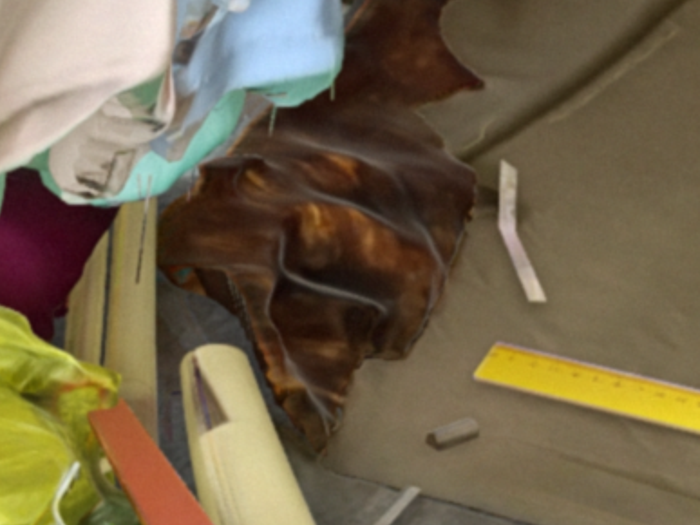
How far into the scene is the brown fabric at x=281, y=232, counting from the camera? Answer in cm. Number only.
259

What distance is there between the reddish-orange strip at x=147, y=469 and the pale pink fabric at x=42, y=58? Answer in cm. Number only.
19

the depth at the reddish-orange strip at x=147, y=469? Answer in cm. Number only.
236

Let me check the distance from the brown fabric at x=281, y=232 to the spot at x=695, y=393. Answer in cm. Number only.
21

